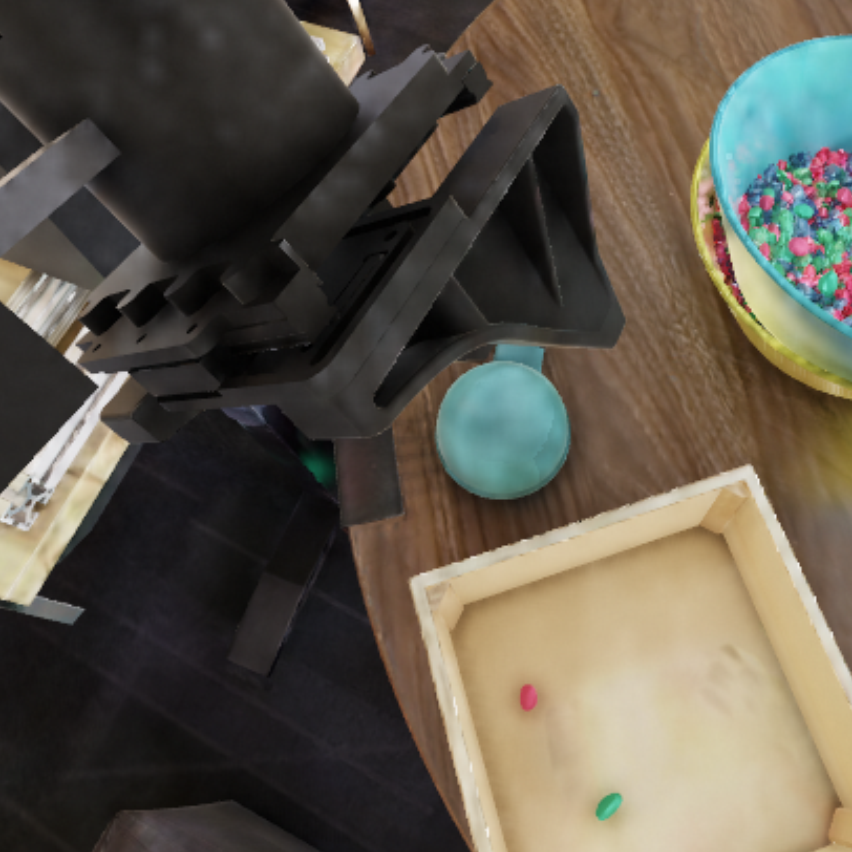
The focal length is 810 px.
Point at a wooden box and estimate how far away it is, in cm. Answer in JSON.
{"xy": [743, 756], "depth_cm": 30.5}
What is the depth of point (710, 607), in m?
0.330
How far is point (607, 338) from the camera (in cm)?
23.4
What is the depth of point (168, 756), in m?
1.228
